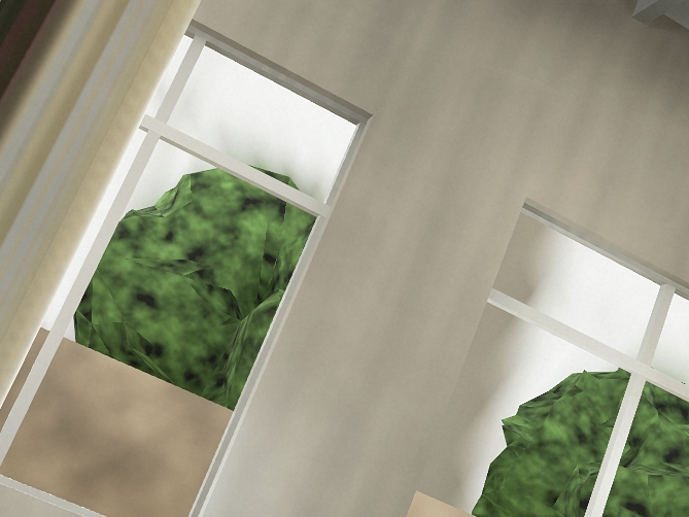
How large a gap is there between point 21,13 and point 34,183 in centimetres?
3.2

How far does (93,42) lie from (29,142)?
0.02m

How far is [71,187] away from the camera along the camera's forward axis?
16.1cm

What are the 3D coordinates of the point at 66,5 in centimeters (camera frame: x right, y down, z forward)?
(-4.2, -3.8, 16.7)

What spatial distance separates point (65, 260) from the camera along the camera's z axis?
0.522 ft

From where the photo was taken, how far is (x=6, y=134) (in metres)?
0.16

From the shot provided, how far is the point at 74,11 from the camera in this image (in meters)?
0.17

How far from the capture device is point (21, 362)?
0.509 feet

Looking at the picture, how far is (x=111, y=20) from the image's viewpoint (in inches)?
6.67

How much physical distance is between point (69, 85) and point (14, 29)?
0.056ft

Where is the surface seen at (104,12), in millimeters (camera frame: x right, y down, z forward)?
(-36, -37, 169)

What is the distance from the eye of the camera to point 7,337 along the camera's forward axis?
0.500 ft

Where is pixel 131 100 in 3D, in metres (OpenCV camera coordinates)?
(-0.032, -0.024, 0.168)

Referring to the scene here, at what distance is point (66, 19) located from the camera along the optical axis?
6.57 inches

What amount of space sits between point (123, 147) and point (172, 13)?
2.4cm

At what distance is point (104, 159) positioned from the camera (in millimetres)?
164
